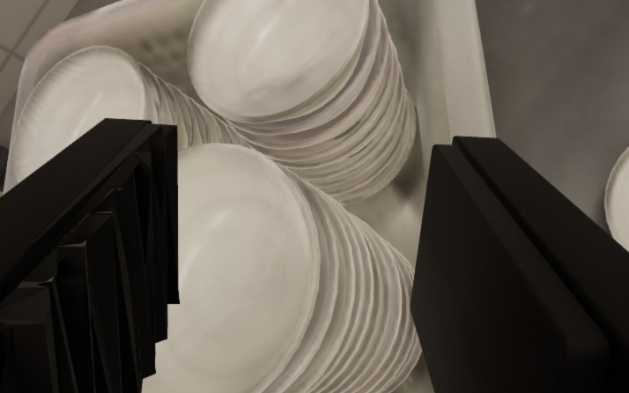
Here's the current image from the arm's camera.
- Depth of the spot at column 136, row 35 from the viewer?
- 0.299 meters
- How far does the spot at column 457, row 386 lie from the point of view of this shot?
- 0.064 meters
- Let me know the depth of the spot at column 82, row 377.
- 0.049 meters
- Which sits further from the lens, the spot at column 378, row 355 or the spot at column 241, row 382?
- the spot at column 378, row 355
